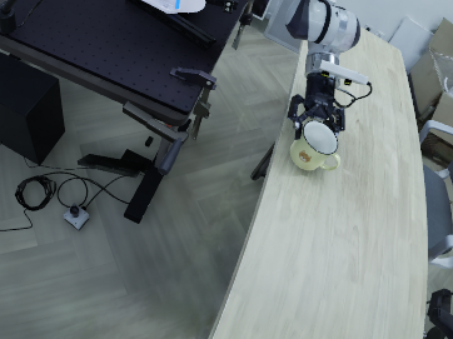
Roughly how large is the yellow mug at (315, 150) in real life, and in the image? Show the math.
Real size: about 11.4 cm
Edge pixels: (315, 120), (315, 168)
Apparent size = 168 - 120 = 48 px
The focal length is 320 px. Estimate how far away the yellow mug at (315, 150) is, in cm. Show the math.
Depth = focal length * real size / apparent size = 320 * 11.4 / 48 = 76.0 cm
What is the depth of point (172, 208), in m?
1.348
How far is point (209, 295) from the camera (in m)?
1.144
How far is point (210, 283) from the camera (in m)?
1.178
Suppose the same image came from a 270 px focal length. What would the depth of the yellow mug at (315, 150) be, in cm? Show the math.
Depth = focal length * real size / apparent size = 270 * 11.4 / 48 = 64.1 cm
